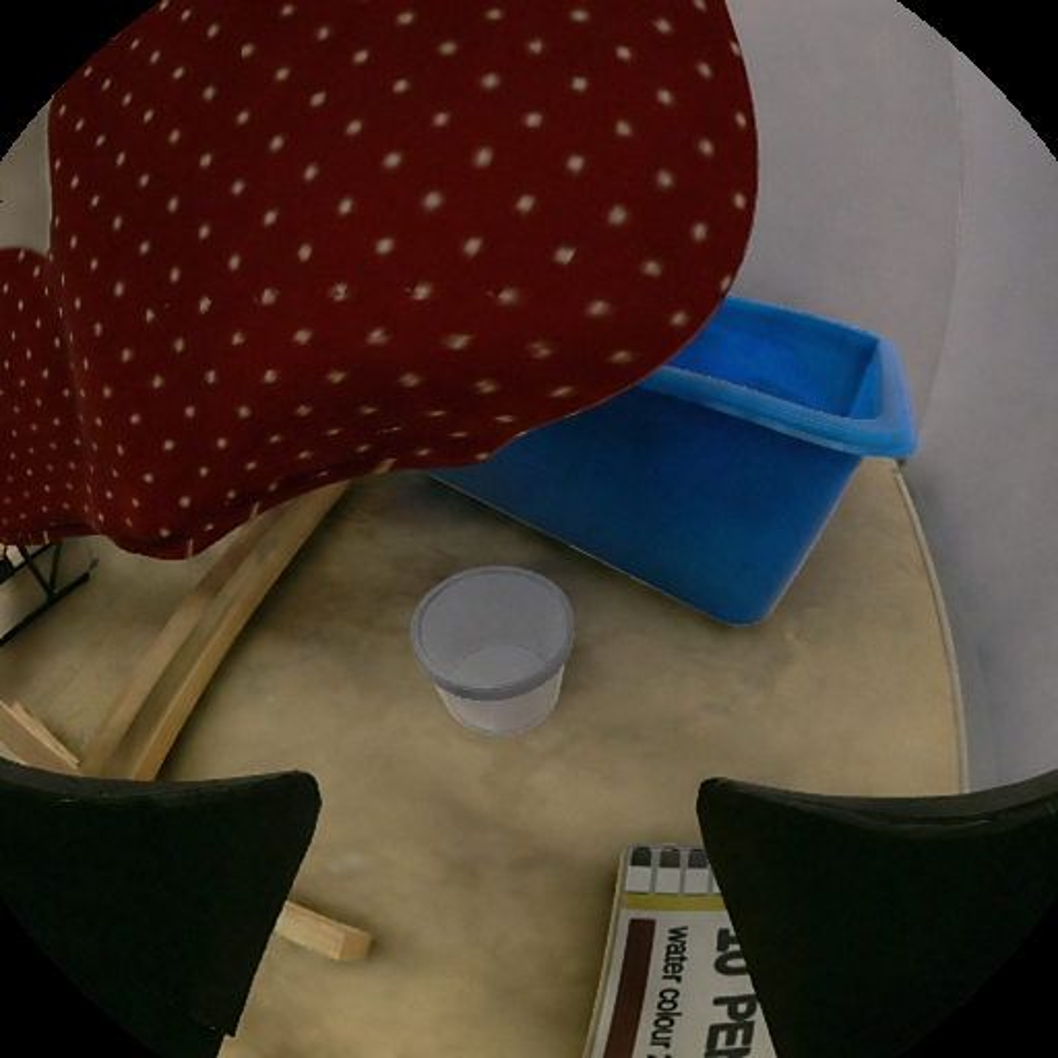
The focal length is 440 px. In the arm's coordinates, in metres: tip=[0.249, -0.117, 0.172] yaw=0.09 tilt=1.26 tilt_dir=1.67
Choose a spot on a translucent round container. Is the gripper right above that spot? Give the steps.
Translucent round container: pixel (468, 716)
Where the gripper would land: (524, 851)
Error right in the image ≈ -0.021 m
Error up in the image ≈ 0.051 m
Image right, in the arm's axes = (cos(yaw), sin(yaw)) = (cos(0.09), sin(0.09)) = (0.996, 0.090)
Image up, in the arm's axes = (-sin(yaw), cos(yaw)) = (-0.090, 0.996)
Move = error right * image right + error up * image up = -0.021 * (0.996, 0.090) + 0.051 * (-0.090, 0.996) = (-0.026, 0.049) m
Target = tip + move = (0.249, -0.117) + (-0.026, 0.049) = (0.223, -0.068) m
Length of the move = sqrt((-0.026)^2 + 0.049^2) = 0.055 m
Lined up (within 0.02 m)? 0.055 >= 0.02, so no
